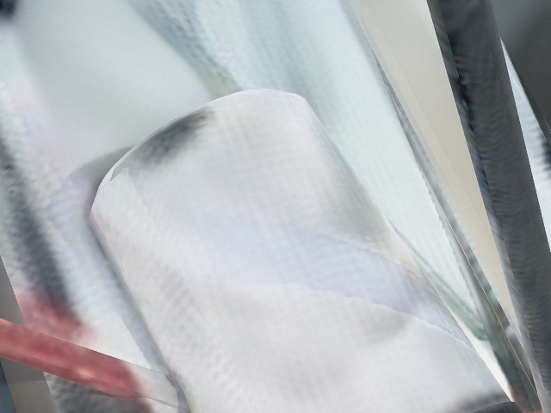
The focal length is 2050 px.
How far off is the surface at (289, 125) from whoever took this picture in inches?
21.7 in
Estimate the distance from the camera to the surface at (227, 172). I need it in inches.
21.2 in
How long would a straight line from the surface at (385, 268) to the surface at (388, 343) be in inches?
0.9 in
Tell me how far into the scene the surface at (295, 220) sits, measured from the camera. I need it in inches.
21.0 in
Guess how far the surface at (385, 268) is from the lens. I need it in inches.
21.1 in
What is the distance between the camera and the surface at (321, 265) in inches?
20.8 in
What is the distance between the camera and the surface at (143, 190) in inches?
21.4 in
